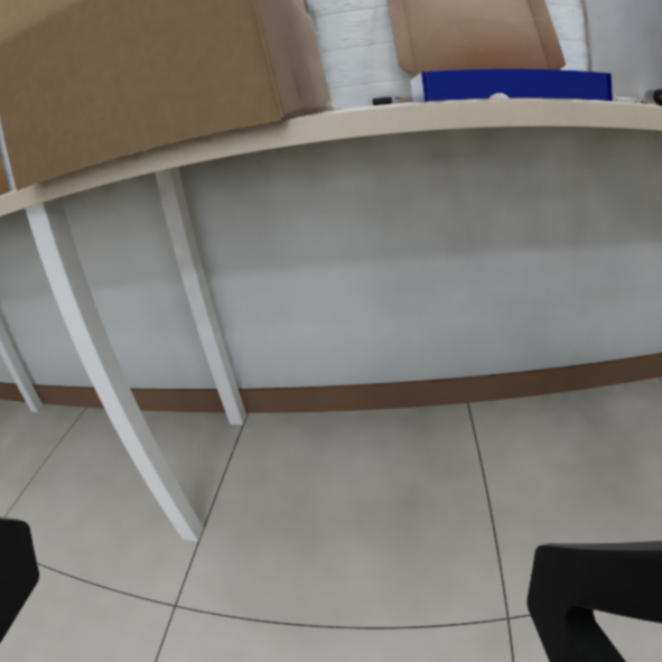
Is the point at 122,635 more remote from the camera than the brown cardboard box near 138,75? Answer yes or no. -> yes
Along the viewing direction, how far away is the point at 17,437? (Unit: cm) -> Around 113.3 centimeters.
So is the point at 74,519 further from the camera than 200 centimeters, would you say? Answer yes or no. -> no
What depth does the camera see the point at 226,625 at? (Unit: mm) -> Estimated at 625 millimeters.
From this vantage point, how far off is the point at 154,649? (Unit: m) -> It's about 0.575 meters away.
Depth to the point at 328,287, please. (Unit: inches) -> Around 37.5 inches.
